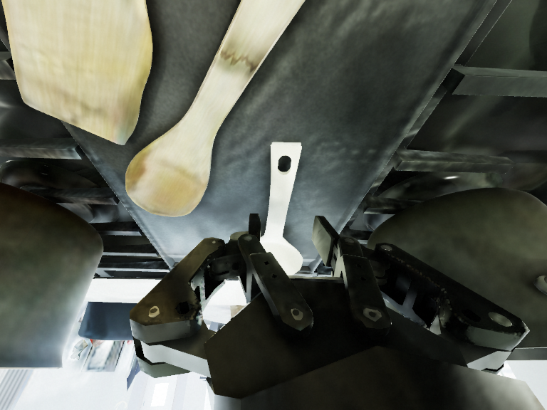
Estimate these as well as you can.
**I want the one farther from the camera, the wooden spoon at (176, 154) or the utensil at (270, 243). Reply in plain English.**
The utensil is further away.

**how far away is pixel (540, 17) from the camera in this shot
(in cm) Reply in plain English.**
Depth: 15.2cm.

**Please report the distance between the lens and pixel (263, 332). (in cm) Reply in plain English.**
Looks like 7.1cm.

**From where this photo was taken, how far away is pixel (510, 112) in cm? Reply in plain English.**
It's about 20.4cm away.

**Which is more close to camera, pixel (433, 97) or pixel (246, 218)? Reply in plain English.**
That would be pixel (433, 97).

